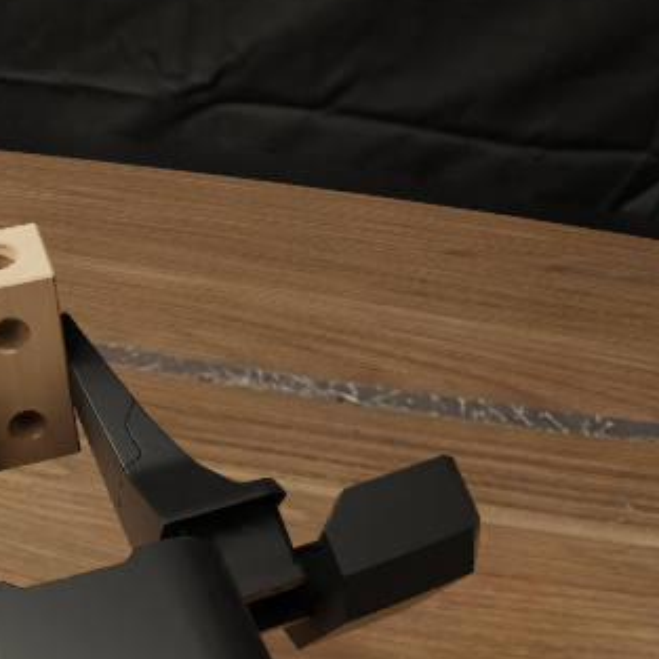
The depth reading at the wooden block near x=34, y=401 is 20 cm.
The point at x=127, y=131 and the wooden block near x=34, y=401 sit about 59 cm from each other.
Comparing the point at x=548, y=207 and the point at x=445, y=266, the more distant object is the point at x=548, y=207.
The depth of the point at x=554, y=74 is 63 cm.
